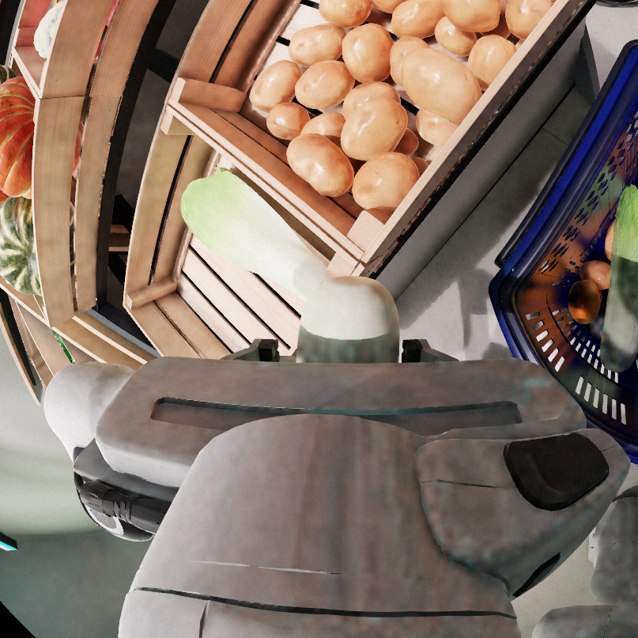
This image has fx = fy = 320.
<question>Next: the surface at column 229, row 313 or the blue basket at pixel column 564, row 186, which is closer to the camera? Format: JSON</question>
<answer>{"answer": "blue basket at pixel column 564, row 186"}</answer>
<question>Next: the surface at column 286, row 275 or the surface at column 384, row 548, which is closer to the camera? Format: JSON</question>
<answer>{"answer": "surface at column 384, row 548"}</answer>
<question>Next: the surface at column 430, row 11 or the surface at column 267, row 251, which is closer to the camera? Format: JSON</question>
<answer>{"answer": "surface at column 430, row 11"}</answer>
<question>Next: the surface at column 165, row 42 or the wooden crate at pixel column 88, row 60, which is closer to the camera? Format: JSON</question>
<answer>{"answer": "wooden crate at pixel column 88, row 60"}</answer>
